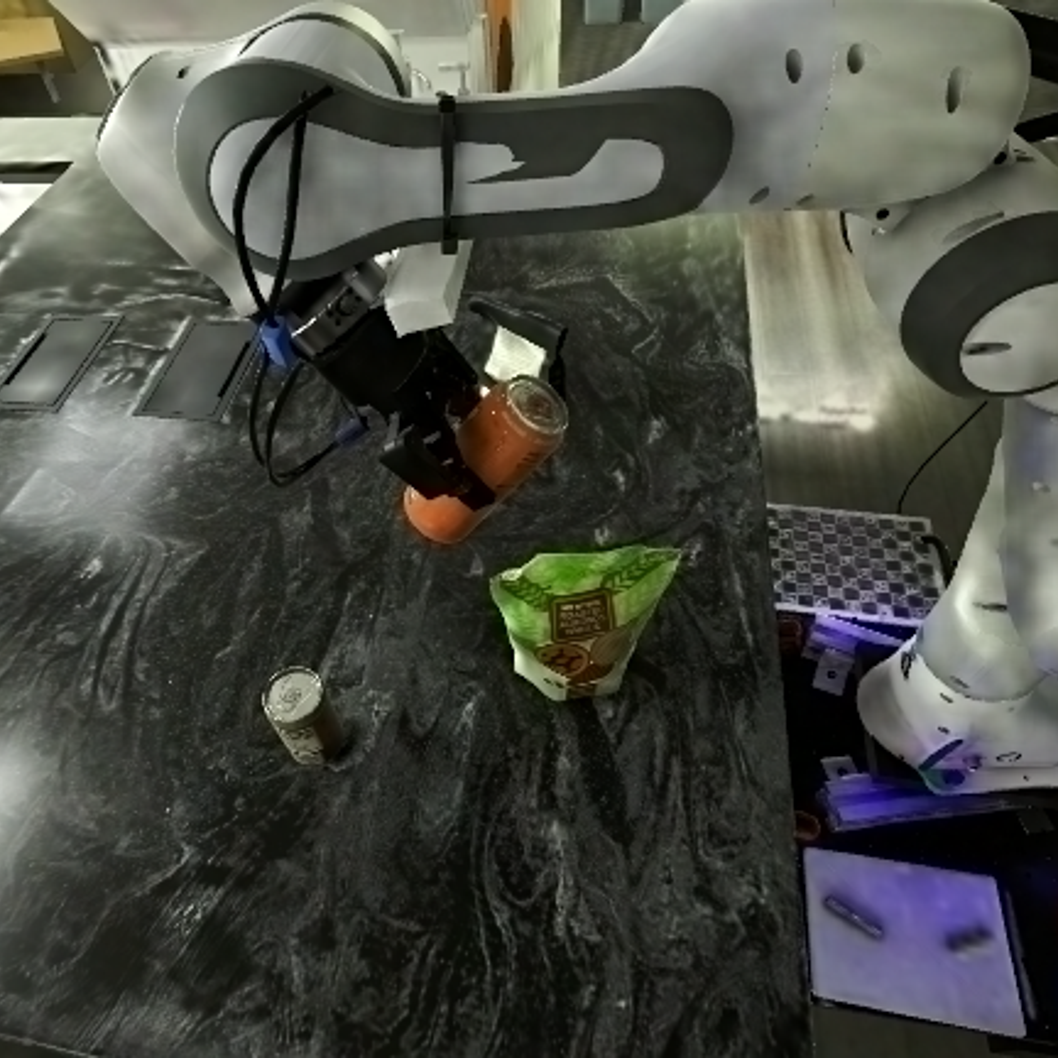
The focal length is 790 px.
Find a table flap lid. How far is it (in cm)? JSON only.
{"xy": [47, 373], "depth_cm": 120.0}
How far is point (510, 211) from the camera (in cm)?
37.8
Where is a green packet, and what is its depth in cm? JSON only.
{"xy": [601, 623], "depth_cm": 71.5}
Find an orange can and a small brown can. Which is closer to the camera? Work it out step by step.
Orange can: at (517, 439), depth ~ 56.1 cm
Small brown can: at (297, 699), depth ~ 70.7 cm
Comparison: 56.1 < 70.7
Answer: orange can
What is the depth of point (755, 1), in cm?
38.1
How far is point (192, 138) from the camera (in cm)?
35.6
